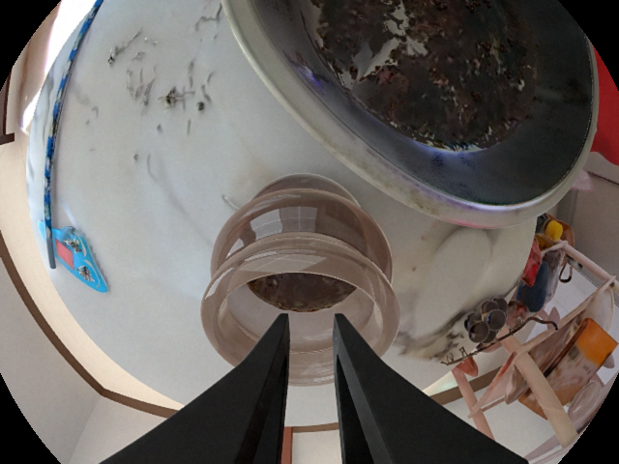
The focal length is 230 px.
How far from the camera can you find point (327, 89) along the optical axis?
0.106 m

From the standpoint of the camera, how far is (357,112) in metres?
0.119

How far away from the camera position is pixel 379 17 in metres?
0.104

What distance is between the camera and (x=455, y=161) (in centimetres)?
12.9

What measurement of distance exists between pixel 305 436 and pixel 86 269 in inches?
62.66

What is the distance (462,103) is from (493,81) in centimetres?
4.2

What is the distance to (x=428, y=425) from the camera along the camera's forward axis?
25 mm

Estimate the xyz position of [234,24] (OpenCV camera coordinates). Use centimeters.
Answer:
(-2.9, -8.1, 6.3)

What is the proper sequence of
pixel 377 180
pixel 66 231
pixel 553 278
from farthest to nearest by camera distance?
pixel 553 278, pixel 66 231, pixel 377 180

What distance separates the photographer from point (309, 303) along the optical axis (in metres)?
0.130

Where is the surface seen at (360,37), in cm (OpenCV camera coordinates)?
(3.3, -12.7, 11.3)

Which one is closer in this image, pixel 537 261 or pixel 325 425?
pixel 537 261

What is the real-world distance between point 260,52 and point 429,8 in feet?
0.437

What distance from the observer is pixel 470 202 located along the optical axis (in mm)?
95

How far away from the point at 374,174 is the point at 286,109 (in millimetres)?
43

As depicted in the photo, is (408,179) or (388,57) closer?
(408,179)

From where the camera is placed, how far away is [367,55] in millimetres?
119
